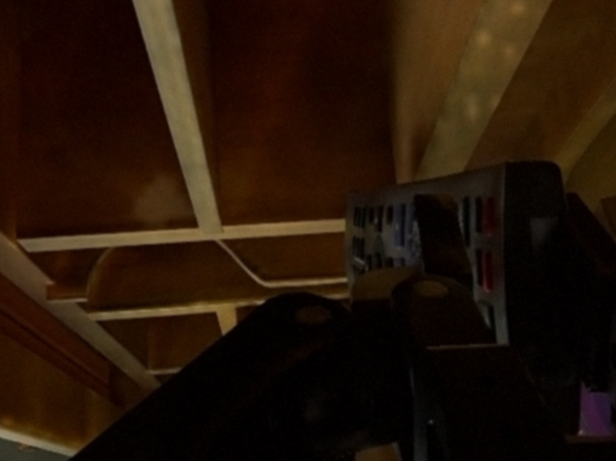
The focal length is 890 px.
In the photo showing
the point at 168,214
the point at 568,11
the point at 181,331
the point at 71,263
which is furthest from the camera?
the point at 181,331

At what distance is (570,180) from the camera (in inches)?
24.47

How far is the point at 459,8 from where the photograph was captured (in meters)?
0.237

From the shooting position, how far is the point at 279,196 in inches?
14.50

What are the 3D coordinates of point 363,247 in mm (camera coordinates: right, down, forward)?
(18, 6, 296)

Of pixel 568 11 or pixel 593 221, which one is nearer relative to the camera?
pixel 593 221

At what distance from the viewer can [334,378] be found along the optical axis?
121mm

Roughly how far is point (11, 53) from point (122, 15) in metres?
0.050

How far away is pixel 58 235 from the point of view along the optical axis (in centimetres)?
36.0

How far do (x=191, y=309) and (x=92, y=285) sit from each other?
5.6cm

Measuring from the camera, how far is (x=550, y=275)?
15.5cm

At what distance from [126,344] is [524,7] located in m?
0.451

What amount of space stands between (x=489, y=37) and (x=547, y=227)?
8.8cm

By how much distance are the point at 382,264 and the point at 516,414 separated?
0.565ft

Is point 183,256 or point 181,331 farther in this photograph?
point 181,331

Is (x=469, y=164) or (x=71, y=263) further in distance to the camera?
(x=469, y=164)

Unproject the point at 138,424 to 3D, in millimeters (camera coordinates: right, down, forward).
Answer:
(-19, 22, 101)

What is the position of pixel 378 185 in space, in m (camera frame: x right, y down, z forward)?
(0.030, -0.019, 0.371)

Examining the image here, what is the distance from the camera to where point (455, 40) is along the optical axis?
24.5 cm

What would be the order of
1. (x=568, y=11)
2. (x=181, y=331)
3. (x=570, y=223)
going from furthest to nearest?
(x=181, y=331), (x=568, y=11), (x=570, y=223)

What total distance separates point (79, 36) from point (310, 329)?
0.989 ft

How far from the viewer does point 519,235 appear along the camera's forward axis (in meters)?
0.155

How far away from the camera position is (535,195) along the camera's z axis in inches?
6.11
